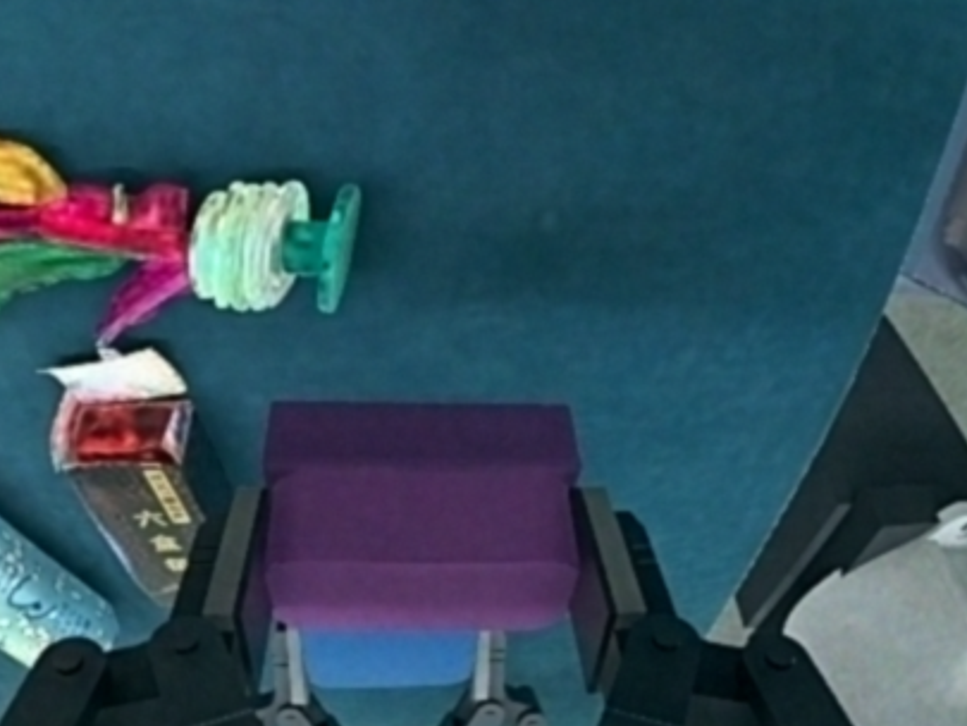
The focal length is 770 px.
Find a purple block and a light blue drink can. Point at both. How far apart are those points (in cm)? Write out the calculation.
Purple block: at (407, 481), depth ~ 15.0 cm
Light blue drink can: at (29, 603), depth ~ 34.0 cm
Offset in the image plane ~ 20.5 cm
Depth offset = 34.0 - 15.0 = 19.0 cm
Straight-line distance = sqrt(offset in the image plane**2 + depth offset**2) = sqrt(20.5**2 + 19.0**2) = 28.0 cm
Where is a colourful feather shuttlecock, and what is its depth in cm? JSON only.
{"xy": [266, 228], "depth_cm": 21.4}
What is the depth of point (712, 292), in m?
0.274
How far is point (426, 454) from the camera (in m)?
0.153
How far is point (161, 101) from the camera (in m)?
0.216
